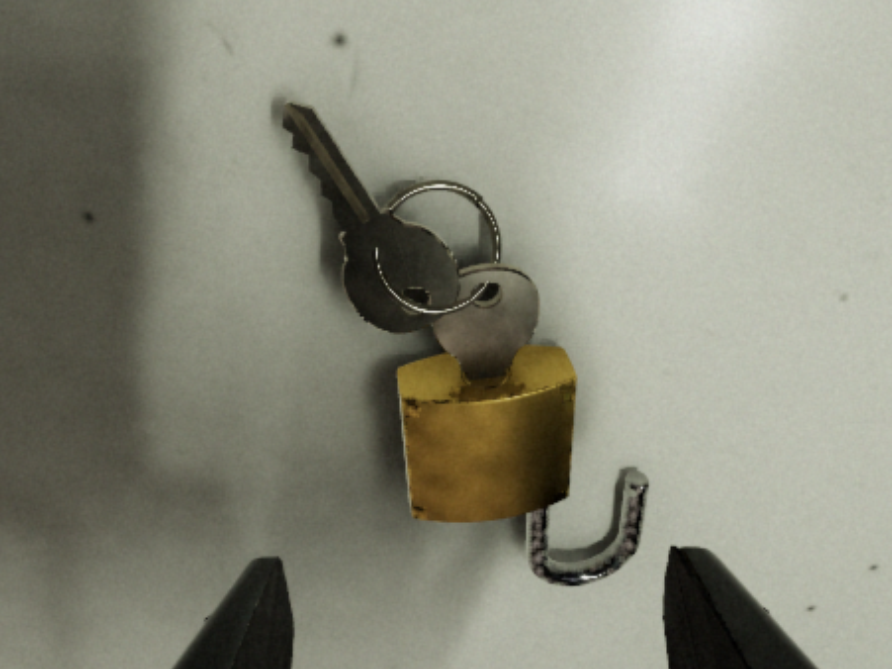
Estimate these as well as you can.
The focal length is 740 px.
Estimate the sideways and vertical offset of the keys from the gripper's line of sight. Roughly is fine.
Left 1 centimetre; up 4 centimetres.

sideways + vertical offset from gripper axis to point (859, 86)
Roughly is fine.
Move 4 centimetres right and 6 centimetres up.

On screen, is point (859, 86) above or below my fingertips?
Point (859, 86) appears above the fingertips in the camera image.

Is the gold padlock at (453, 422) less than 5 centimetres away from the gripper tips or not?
Yes.

